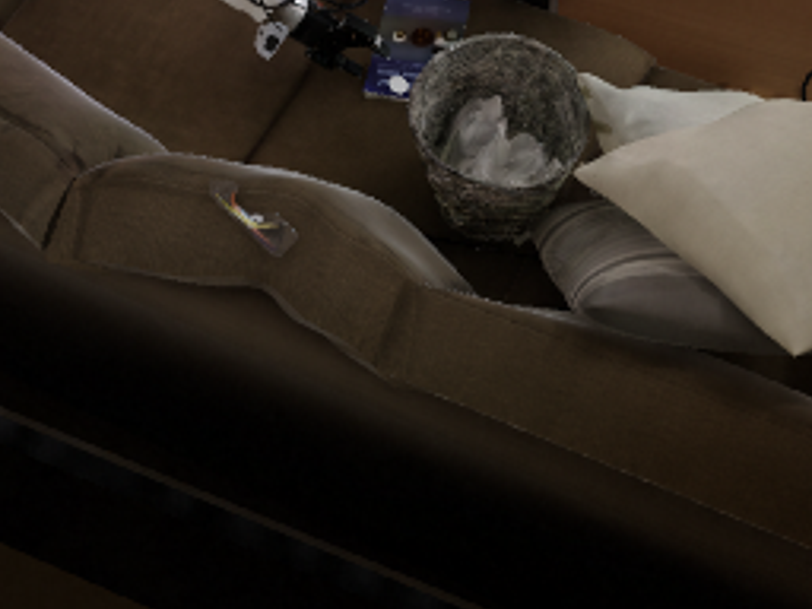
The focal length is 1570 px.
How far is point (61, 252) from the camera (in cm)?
223.5
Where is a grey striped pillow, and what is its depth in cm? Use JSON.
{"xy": [661, 309], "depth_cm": 200.9}
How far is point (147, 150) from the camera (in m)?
2.457
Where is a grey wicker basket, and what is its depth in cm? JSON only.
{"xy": [556, 93], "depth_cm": 251.7}
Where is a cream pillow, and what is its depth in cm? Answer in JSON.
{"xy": [791, 204], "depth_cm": 204.7}
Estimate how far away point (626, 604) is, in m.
2.398
